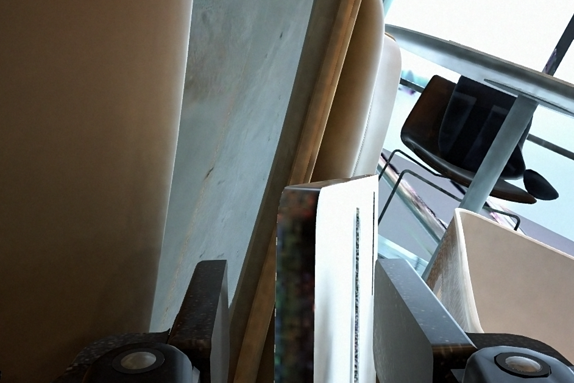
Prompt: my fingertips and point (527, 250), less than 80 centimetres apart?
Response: Yes

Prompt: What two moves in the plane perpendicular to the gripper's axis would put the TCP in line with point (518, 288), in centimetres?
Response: To center point (518, 288) on the tool axis, the gripper moves 22.2 centimetres right and 12.8 centimetres down.

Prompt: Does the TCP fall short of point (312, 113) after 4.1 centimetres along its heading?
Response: Yes

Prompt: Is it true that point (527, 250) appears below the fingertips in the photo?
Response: No.

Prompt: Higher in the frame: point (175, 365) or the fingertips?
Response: The fingertips are higher in the frame.

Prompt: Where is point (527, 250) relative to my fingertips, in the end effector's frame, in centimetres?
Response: Move 22.9 centimetres right, 9.4 centimetres down and 34.0 centimetres forward.

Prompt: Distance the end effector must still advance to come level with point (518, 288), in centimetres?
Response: Approximately 34.0 centimetres.

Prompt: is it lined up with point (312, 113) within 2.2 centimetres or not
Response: No

